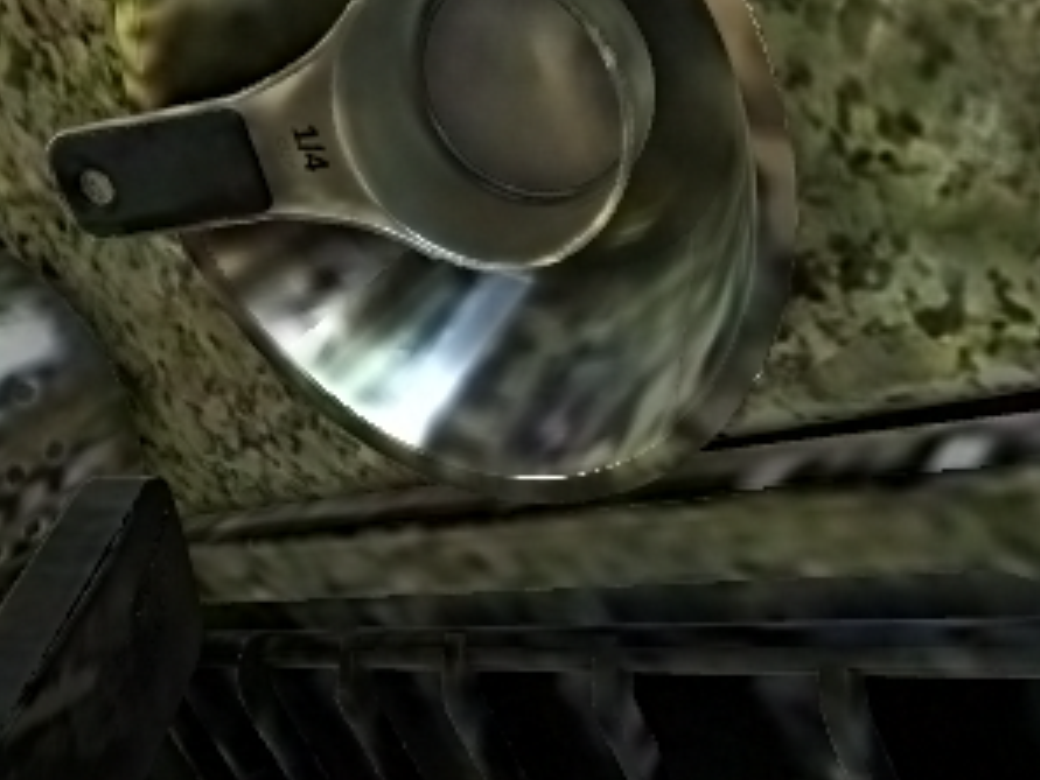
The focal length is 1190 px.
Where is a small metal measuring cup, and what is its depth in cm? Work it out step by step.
Location: (467, 110)
Edges: (158, 110), (654, 110)
Size in pixels = 654 − 158 = 496 px
Actual size ≈ 9.6 cm
Depth = focal length × actual size / size in pixels = 1190 × 9.6 / 496 = 23.0 cm
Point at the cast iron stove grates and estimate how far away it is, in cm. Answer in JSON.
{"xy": [1020, 652], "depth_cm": 22.3}
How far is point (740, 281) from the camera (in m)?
0.197
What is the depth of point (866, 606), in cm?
26.1
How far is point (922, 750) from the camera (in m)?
0.273
